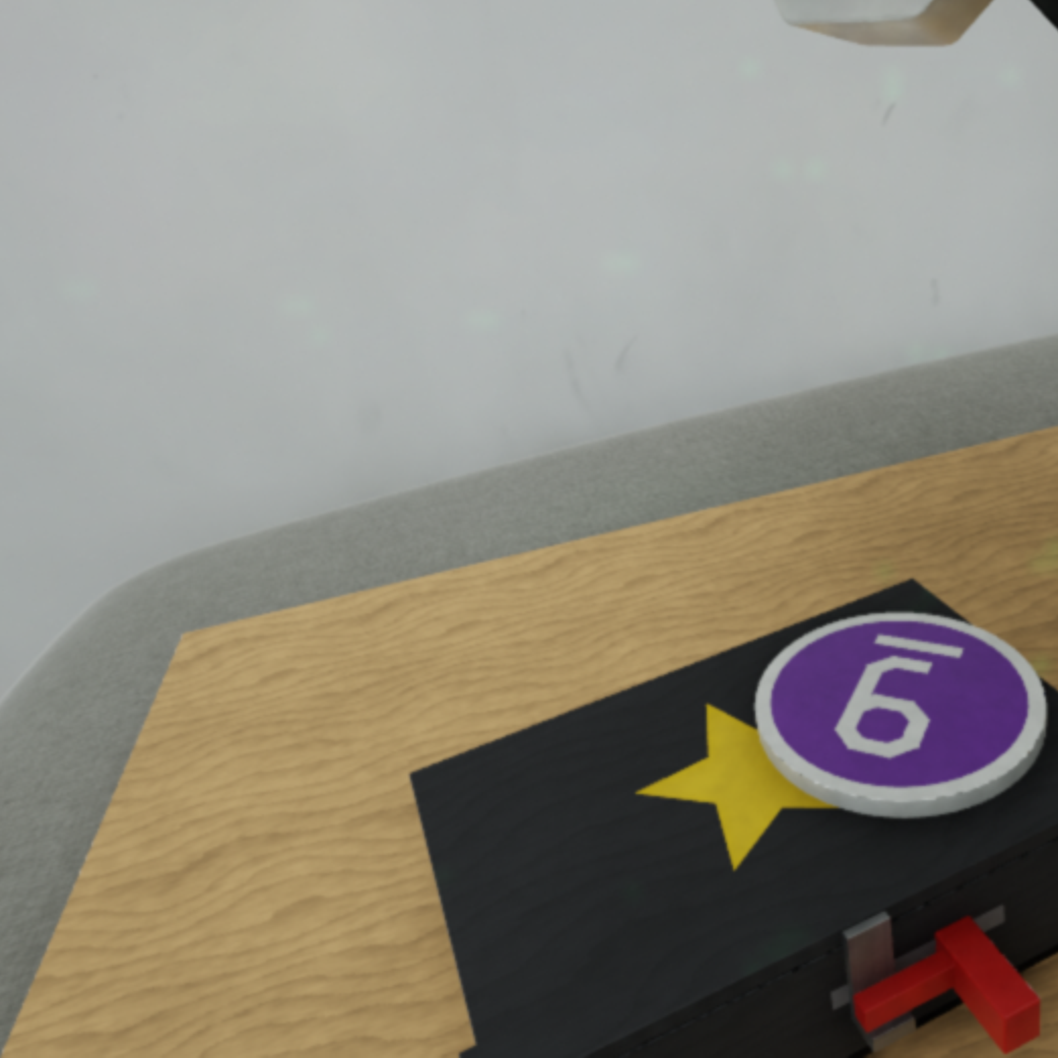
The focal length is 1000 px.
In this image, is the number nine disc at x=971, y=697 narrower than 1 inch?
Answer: no
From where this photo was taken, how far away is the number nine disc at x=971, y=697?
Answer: 8.5 inches
